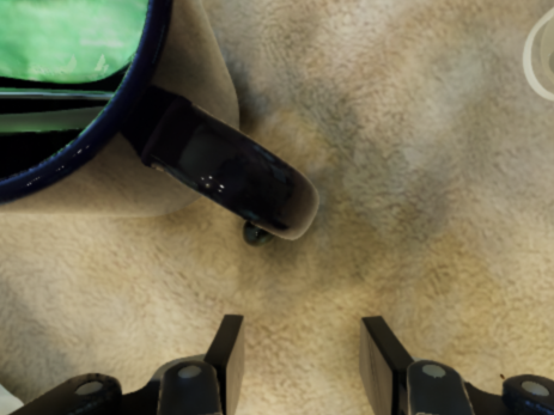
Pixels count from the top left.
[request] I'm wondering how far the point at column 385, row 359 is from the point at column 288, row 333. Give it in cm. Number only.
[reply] 6.5
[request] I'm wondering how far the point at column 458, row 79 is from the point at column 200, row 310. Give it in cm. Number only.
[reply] 14.5
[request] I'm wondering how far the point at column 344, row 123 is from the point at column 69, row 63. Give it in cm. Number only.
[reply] 9.9
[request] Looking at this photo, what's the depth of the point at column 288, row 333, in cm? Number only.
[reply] 15.4
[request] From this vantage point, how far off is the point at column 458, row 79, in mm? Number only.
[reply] 157
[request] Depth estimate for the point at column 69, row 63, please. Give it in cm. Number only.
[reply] 9.4
